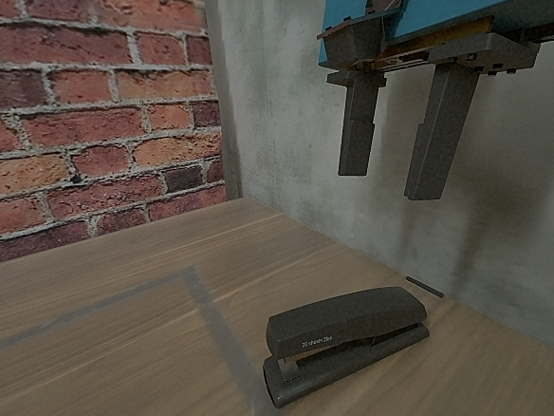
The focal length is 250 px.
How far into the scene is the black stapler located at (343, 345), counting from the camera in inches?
9.4 inches or so.
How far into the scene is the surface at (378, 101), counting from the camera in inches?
11.5 inches or so.
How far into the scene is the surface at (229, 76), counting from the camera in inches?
24.3 inches or so.
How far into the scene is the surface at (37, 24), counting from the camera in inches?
15.8 inches or so.
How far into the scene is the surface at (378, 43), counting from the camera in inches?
4.8 inches or so.
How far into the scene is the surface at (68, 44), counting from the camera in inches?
16.9 inches or so.
